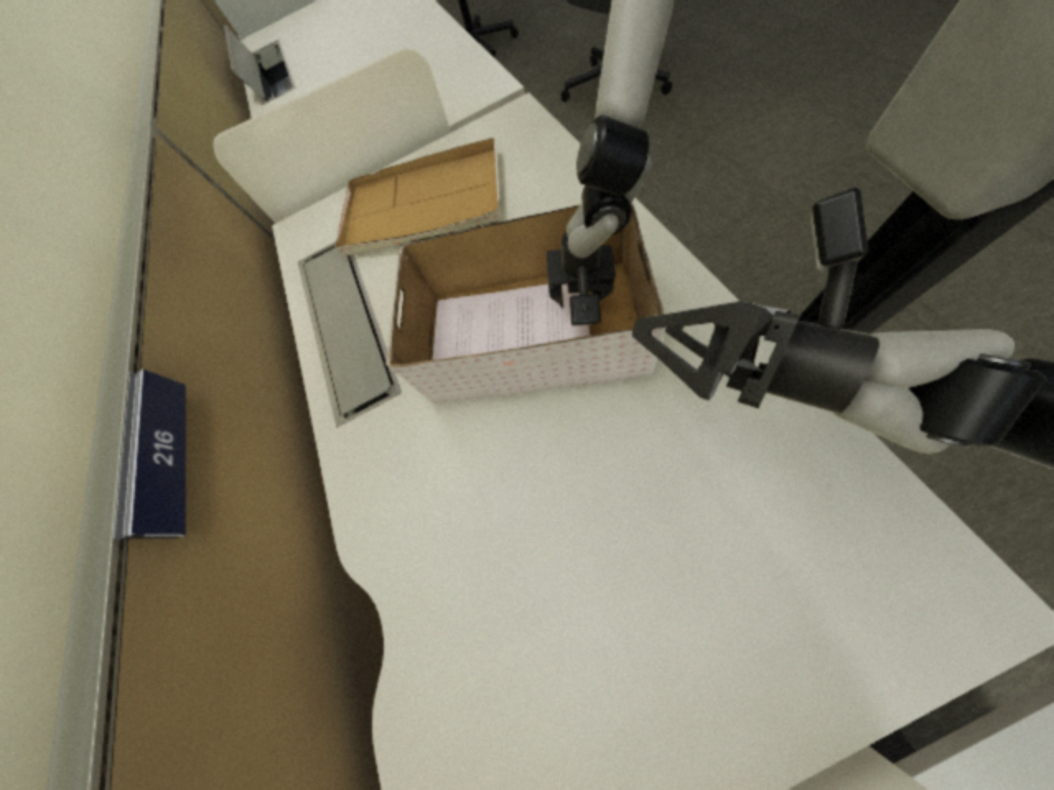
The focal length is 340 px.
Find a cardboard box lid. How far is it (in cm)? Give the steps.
Pixel: (450, 198)
Edge pixels: (339, 217), (497, 178)
Size in the image = sqrt((497 - 339)^2 + (217 - 178)^2) = 163 px
Actual size: about 40.6 cm
Distance from the camera = focal length * actual size / size in the image = 340 * 40.6 / 163 = 84.7 cm
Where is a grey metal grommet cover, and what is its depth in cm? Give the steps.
Pixel: (326, 270)
Edge pixels: (321, 336), (370, 323)
Size in the image = sqrt((370 - 321)^2 + (336 - 323)^2) = 51 px
Actual size: about 11.5 cm
Distance from the camera = focal length * actual size / size in the image = 340 * 11.5 / 51 = 76.7 cm
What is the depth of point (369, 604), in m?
0.617
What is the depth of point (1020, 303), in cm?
118.3
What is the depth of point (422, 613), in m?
0.495
